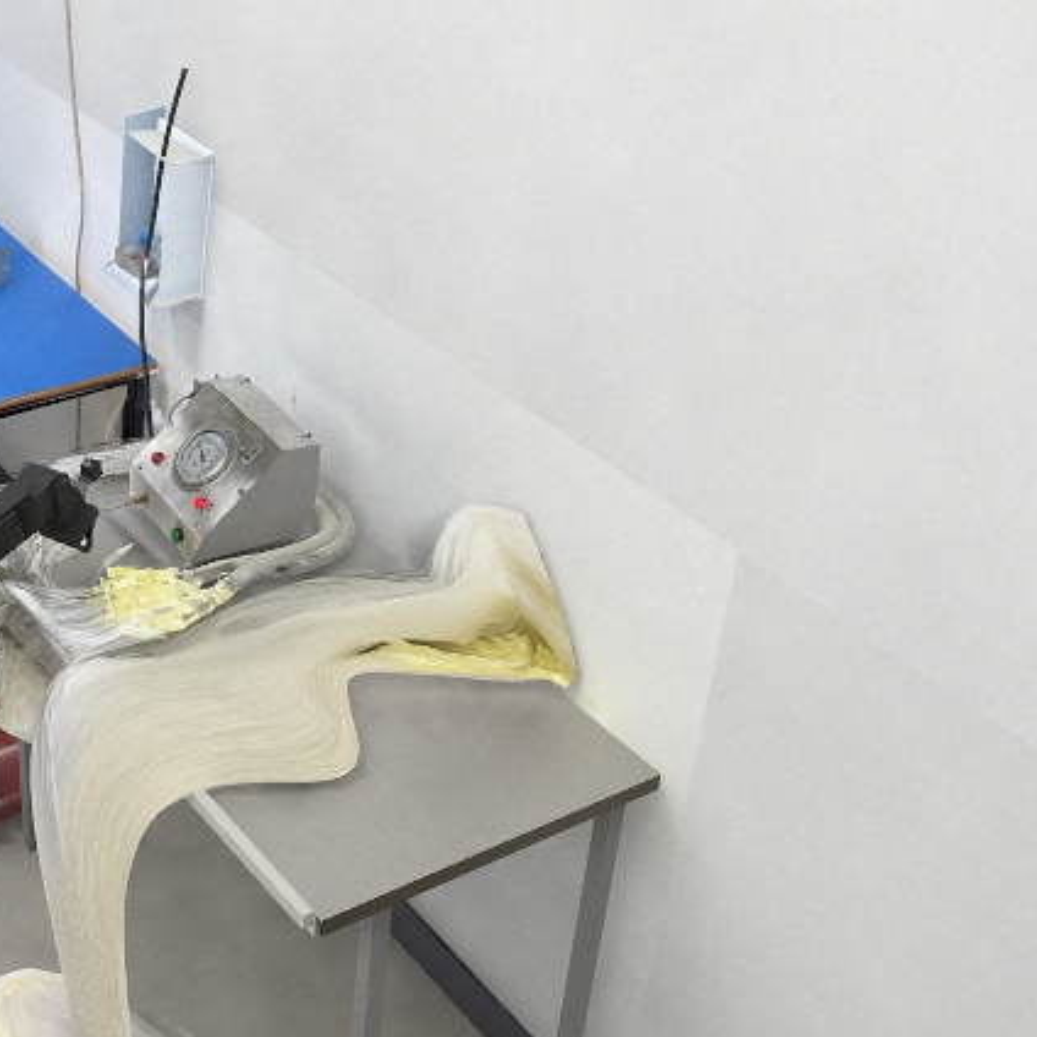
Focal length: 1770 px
Not the length, the width: how wide is the metal pressure tester located at (262, 478)?
Somewhere near 0.30 meters.

Please tell me the depth of the metal pressure tester located at (262, 478) as seen from the camera.
The depth is 2.88 meters.

